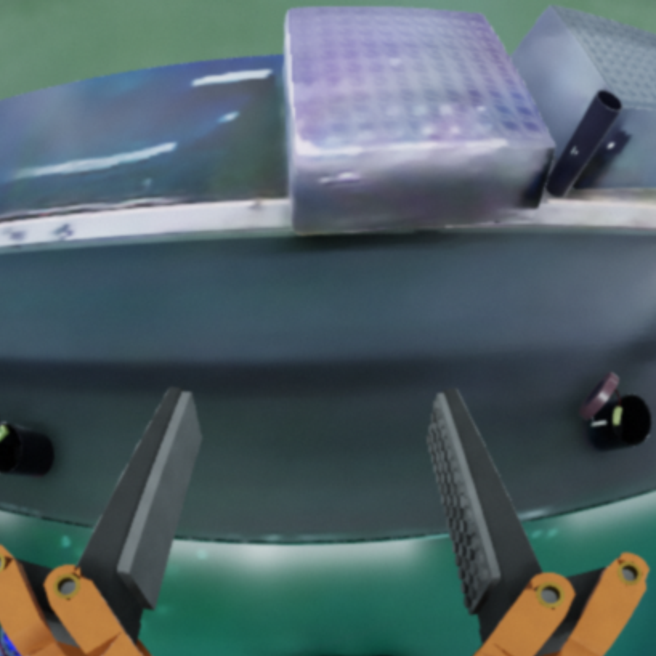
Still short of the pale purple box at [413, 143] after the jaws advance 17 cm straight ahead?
Yes.
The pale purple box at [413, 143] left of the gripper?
No.
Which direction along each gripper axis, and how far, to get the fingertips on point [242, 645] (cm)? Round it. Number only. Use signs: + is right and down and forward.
[-9, 42, 6]
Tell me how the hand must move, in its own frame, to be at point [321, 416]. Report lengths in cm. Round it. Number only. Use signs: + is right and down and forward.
[0, 25, 27]
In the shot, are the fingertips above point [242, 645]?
Yes.
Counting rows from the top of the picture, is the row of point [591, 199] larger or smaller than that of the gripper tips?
Smaller.
